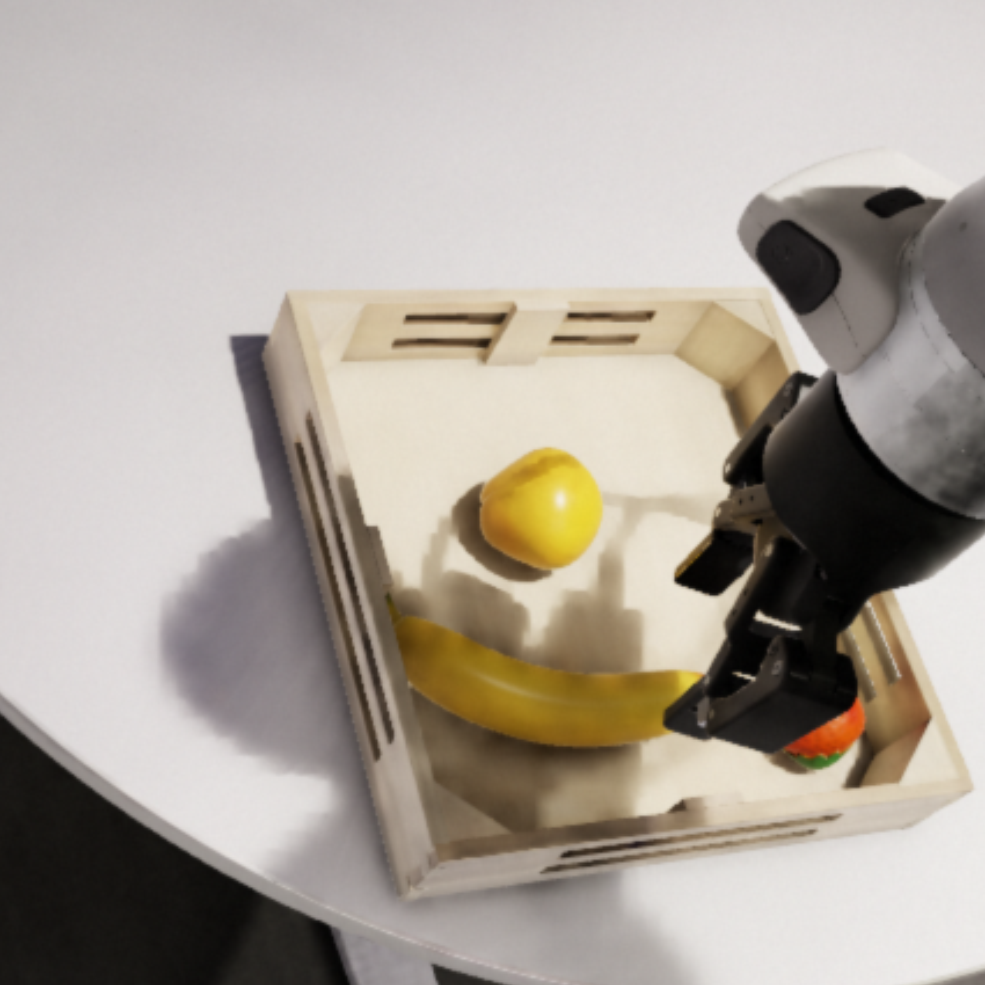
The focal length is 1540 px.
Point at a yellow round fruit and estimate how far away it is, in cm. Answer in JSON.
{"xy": [552, 494], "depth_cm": 74.0}
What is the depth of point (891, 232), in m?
0.467
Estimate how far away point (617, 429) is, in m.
0.842
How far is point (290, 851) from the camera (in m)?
0.688
